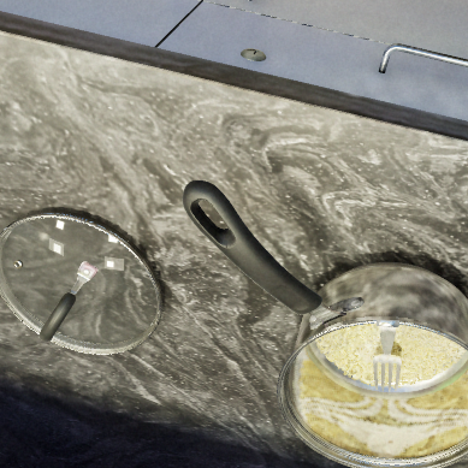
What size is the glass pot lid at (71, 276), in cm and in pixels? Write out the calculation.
Real size ≈ 16.6 cm
Edges: (15, 220), (140, 345)
Size in pixels = √((140 − 15)² + (345 − 220)²) = 177 px
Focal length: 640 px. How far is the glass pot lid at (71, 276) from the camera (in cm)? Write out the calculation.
Depth = focal length × real size ÷ size in pixels = 640 × 16.6 ÷ 177 = 60.0 cm
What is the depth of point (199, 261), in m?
0.583
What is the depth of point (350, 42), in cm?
63.1
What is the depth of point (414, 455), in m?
0.561
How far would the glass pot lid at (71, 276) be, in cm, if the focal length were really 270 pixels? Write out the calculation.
Depth = focal length × real size ÷ size in pixels = 270 × 16.6 ÷ 177 = 25.3 cm
